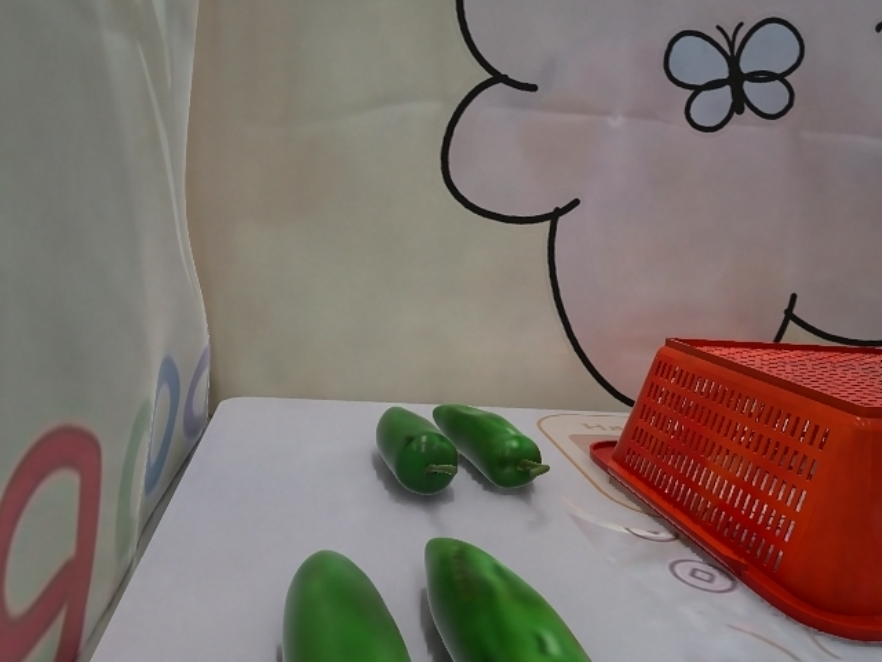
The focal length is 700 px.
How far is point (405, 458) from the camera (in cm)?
43.1
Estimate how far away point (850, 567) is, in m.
0.342
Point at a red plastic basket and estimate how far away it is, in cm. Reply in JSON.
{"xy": [841, 544], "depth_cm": 34.4}
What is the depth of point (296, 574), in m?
0.282
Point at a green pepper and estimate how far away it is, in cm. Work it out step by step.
Pixel: (415, 437)
Edges: (392, 472), (436, 428)
Span in pixels = √((436 − 392)² + (472 − 428)²) = 62 px
True span ≈ 4.1 cm
Distance = focal length × true span / span in pixels = 700 × 4.1 / 62 = 46.3 cm
